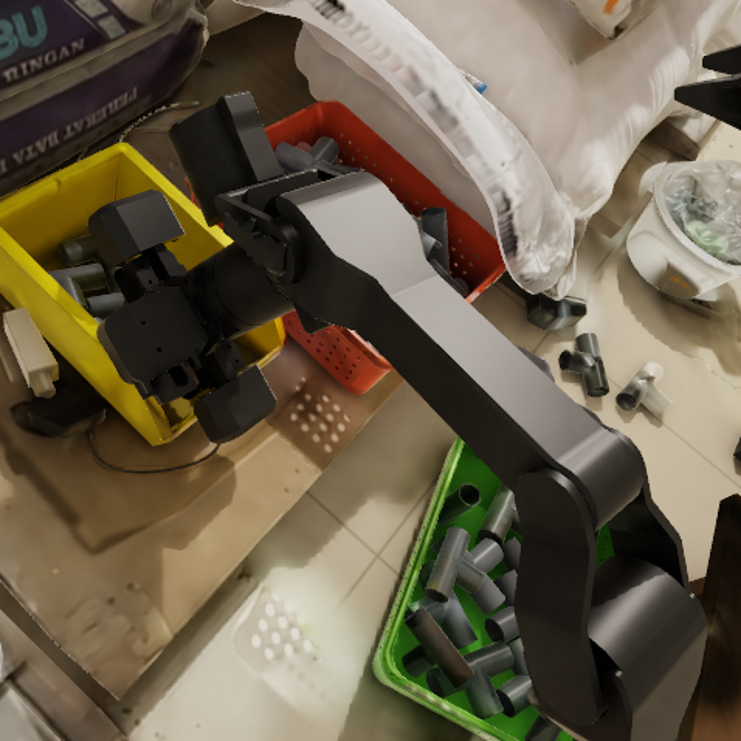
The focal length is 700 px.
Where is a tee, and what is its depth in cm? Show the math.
Location: (456, 667)
Edge pixels: (407, 672), (449, 639)
Size in pixels = sqrt((449 - 407)^2 + (672 - 639)^2) = 53 px
Physical size: about 4.5 cm
Distance = focal length * physical size / size in pixels = 700 * 4.5 / 53 = 59.4 cm
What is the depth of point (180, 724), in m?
0.523
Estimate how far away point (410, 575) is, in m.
0.560
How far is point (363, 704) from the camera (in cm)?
57.0
